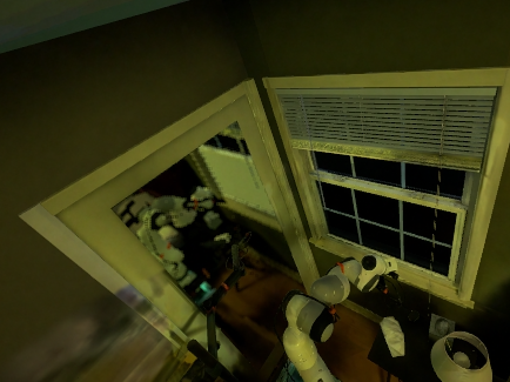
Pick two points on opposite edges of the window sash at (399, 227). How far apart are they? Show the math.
Real size ≈ 82.7 cm
Endpoints: (317, 206), (461, 244)
Size in pixels = sqrt((461 - 317)^2 + (244 - 206)^2) = 149 px
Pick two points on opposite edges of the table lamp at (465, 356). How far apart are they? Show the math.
Real size ≈ 23.9 cm
Endpoints: (431, 356), (488, 356)
Size in pixels = 488 - 431 = 57 px
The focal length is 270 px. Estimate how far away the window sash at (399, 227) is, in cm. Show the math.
Depth = focal length * real size / size in pixels = 270 * 82.7 / 149 = 149.9 cm
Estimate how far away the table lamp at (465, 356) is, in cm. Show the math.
Depth = focal length * real size / size in pixels = 270 * 23.9 / 57 = 113.2 cm
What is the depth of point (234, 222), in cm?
148.2
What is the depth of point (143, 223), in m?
1.084
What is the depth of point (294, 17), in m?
1.038
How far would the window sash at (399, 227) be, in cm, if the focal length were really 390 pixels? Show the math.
Depth = focal length * real size / size in pixels = 390 * 82.7 / 149 = 216.5 cm
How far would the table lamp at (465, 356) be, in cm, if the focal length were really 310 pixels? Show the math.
Depth = focal length * real size / size in pixels = 310 * 23.9 / 57 = 130.0 cm
